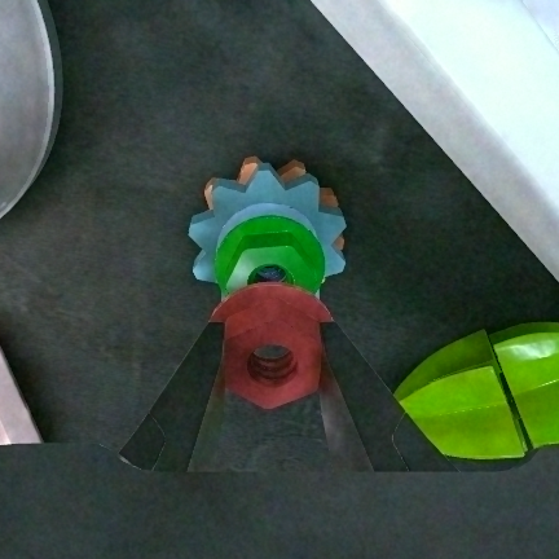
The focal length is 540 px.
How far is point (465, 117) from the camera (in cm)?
6.8
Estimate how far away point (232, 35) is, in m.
0.167
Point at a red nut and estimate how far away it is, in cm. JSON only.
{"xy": [254, 309], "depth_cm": 13.2}
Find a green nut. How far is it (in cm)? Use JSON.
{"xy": [277, 236], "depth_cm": 15.9}
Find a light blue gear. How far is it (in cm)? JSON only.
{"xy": [303, 185], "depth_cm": 17.1}
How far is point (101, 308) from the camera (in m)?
0.212
